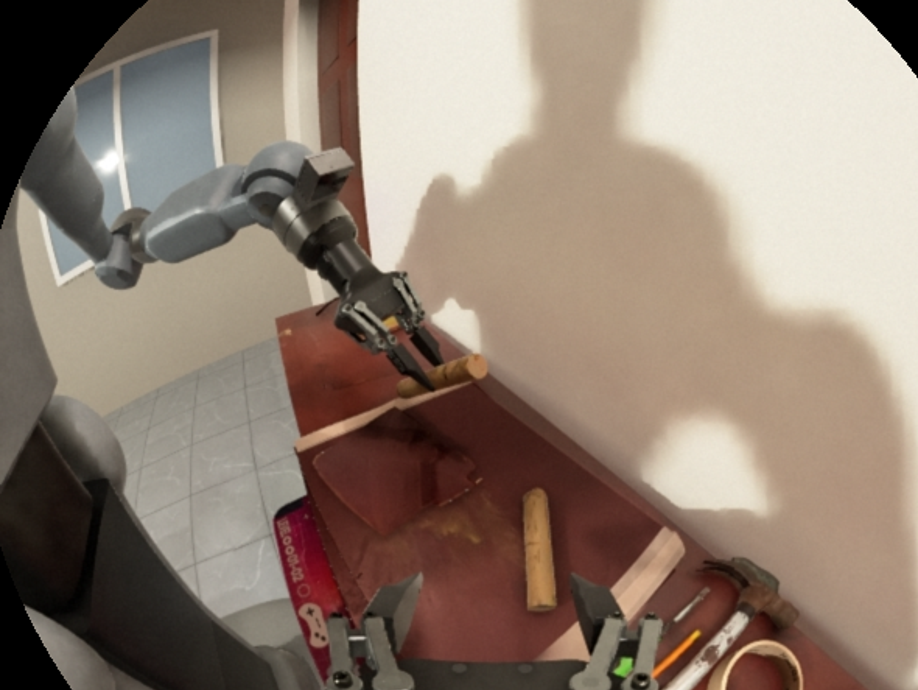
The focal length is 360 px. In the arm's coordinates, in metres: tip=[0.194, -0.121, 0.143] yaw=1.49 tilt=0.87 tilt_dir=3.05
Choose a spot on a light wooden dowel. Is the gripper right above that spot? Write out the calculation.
Light wooden dowel: pixel (470, 368)
Spot straight below the gripper: (495, 628)
Offset right in the picture ≈ -0.020 m
Offset up in the picture ≈ 0.178 m
Picture right, in the arm's axes = (cos(yaw), sin(yaw)) = (cos(1.49), sin(1.49)) = (0.081, 0.997)
Picture up, in the arm's axes = (-sin(yaw), cos(yaw)) = (-0.997, 0.081)
Move = offset right × picture right + offset up × picture up = -0.020 × (0.081, 0.997) + 0.178 × (-0.997, 0.081) = (-0.179, -0.006) m
Goal = tip + move = (0.194, -0.121) + (-0.179, -0.006) = (0.015, -0.127) m
Length of the move = √((-0.179)² + (-0.006)²) = 0.179 m
Lined up (within 0.02 m)? 0.179 ≥ 0.02, so no
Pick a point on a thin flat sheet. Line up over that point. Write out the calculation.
Thin flat sheet: pixel (394, 489)
Spot straight below the gripper: (495, 628)
Offset right in the picture ≈ -0.107 m
Offset up in the picture ≈ 0.144 m
Picture right, in the arm's axes = (cos(yaw), sin(yaw)) = (cos(1.49), sin(1.49)) = (0.081, 0.997)
Picture up, in the arm's axes = (-sin(yaw), cos(yaw)) = (-0.997, 0.081)
Move = offset right × picture right + offset up × picture up = -0.107 × (0.081, 0.997) + 0.144 × (-0.997, 0.081) = (-0.152, -0.095) m
Goal = tip + move = (0.194, -0.121) + (-0.152, -0.095) = (0.042, -0.216) m
Length of the move = √((-0.152)² + (-0.095)²) = 0.179 m
Lined up already (within 0.02 m)? 0.179 ≥ 0.02, so no
